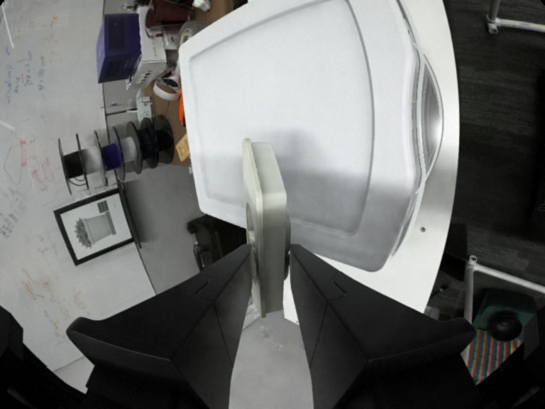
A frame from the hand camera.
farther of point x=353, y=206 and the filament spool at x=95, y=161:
The filament spool at x=95, y=161
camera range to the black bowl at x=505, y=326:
54.9 centimeters
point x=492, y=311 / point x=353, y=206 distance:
114.1 centimeters
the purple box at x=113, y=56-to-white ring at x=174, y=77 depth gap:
15.9 centimeters
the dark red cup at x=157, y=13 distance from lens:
40.0 centimeters
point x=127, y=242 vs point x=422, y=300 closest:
Point x=422, y=300
